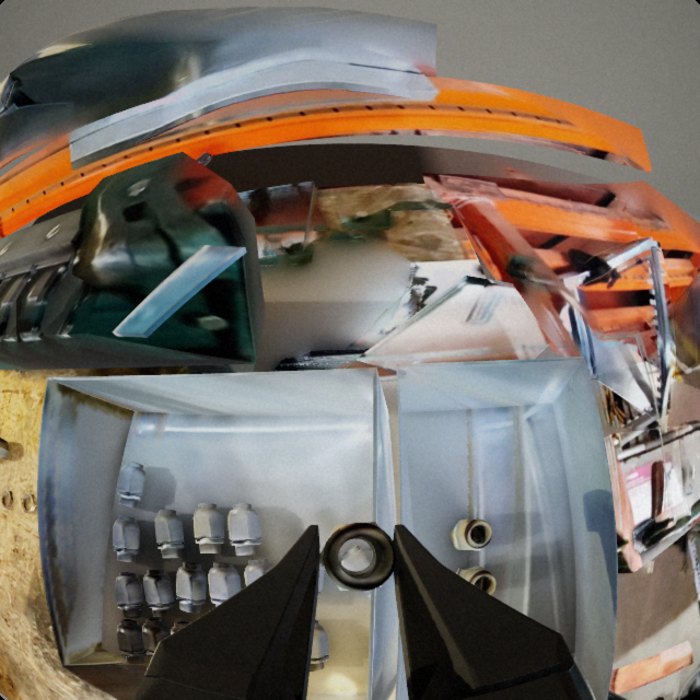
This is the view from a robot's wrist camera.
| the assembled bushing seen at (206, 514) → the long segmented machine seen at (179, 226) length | 22.1 cm. |
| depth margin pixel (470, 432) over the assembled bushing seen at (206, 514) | 6.0 cm. |
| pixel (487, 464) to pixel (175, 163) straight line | 33.9 cm. |
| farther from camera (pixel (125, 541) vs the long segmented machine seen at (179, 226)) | Pixel (125, 541). |
